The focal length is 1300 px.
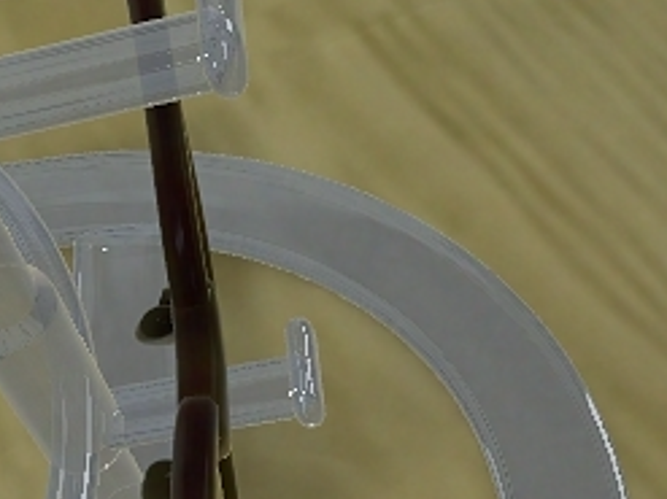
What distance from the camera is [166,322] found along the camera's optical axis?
0.500 ft

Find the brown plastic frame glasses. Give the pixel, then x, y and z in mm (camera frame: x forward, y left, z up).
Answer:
(198,473), at (127, 13, -22)

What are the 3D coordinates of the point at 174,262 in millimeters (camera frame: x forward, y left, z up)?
(143, 18, -1)

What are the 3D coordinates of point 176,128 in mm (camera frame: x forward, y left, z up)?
(149, 18, 14)

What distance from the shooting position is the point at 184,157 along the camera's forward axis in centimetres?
14.8

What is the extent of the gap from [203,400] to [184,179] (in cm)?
2.6

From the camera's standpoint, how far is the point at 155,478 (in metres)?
0.14

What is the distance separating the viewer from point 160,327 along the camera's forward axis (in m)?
0.15

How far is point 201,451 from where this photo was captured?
0.423 ft

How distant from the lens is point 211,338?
0.14m

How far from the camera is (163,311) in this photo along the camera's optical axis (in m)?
0.15

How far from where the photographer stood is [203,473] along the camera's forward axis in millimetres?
127
